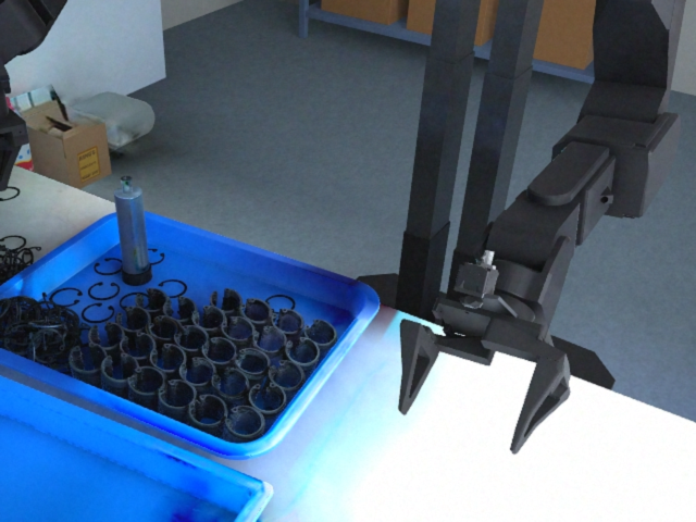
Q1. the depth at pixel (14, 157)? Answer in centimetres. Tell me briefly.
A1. Looks like 95.5 cm.

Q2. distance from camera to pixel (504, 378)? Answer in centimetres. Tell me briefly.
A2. 85.1 cm, roughly.

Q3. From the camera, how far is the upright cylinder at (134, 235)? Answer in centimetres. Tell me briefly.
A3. Around 90.7 cm.

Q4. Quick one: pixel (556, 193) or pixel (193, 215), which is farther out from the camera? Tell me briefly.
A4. Looks like pixel (193, 215).

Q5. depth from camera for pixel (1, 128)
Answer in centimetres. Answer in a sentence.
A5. The depth is 89.3 cm.

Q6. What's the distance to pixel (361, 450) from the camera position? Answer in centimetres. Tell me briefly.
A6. About 75.4 cm from the camera.

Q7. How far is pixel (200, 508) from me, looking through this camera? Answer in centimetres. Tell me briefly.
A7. Around 68.4 cm.

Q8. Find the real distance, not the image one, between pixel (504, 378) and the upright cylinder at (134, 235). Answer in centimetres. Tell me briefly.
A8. About 44.9 cm apart.

